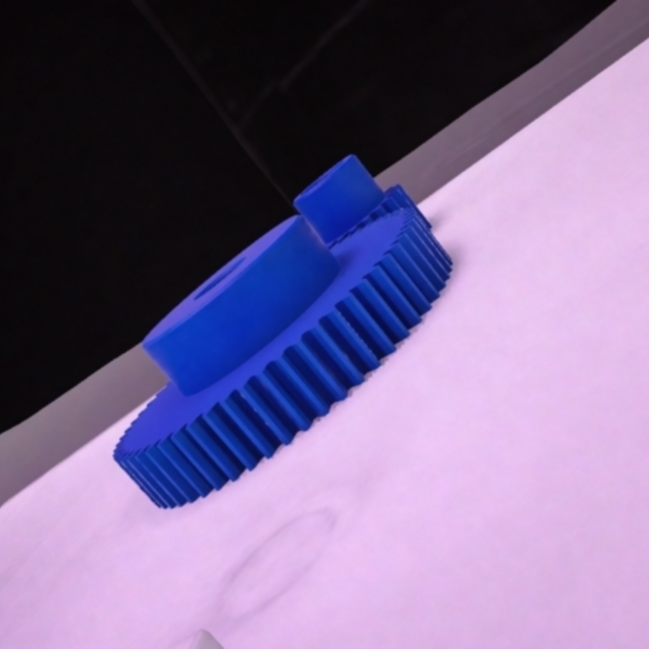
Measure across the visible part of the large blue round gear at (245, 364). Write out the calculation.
Real span: about 5.7 cm
Opposite edges: (121, 468), (420, 219)
Span in pixels = sqrt((420 - 121)^2 + (468 - 219)^2) = 389 px
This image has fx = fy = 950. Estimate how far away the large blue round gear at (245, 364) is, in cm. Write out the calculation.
Distance = focal length * real span / span in pixels = 950 * 5.7 / 389 = 13.9 cm
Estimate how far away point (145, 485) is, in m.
0.14
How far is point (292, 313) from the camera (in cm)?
13.9
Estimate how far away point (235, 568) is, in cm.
10.1
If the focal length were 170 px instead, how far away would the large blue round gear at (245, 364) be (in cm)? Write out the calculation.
Distance = focal length * real span / span in pixels = 170 * 5.7 / 389 = 2.5 cm
